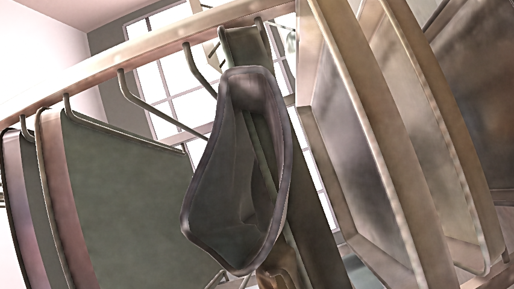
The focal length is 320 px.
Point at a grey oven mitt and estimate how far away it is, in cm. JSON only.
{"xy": [209, 211], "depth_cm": 25.2}
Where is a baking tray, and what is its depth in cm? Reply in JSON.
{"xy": [377, 195], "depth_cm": 45.8}
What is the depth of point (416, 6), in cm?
96.1
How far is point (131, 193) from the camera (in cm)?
47.4
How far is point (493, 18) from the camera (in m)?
0.446
